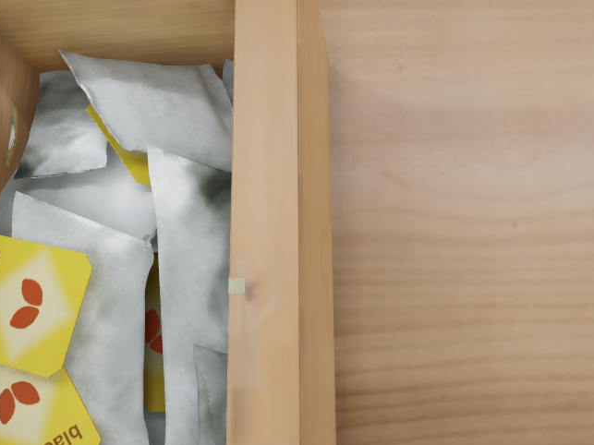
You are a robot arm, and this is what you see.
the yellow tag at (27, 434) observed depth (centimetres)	14
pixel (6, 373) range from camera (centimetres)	14
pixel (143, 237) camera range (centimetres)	15
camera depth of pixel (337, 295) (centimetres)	19
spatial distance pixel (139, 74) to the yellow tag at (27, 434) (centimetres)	9
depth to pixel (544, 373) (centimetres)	18
